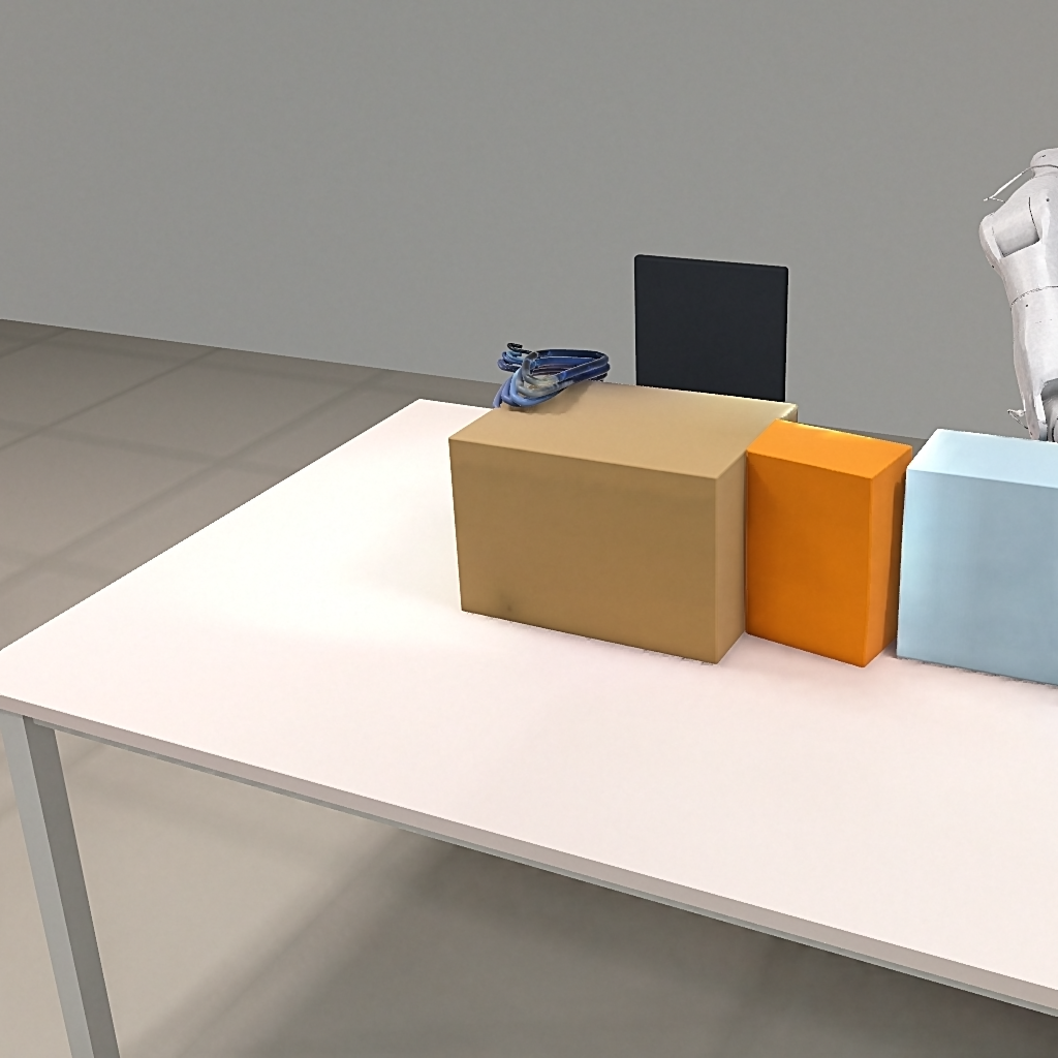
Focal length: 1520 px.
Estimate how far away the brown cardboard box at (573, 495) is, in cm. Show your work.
Physical span ≈ 42.0 cm
Edges: (450, 470), (745, 532)
Span in pixels = √((745 - 450)² + (532 - 470)²) = 301 px
Depth = focal length · physical span / span in pixels = 1520 · 42.0 / 301 = 212.1 cm
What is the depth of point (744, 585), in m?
2.10
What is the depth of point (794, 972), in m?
2.59
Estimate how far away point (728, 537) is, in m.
2.01
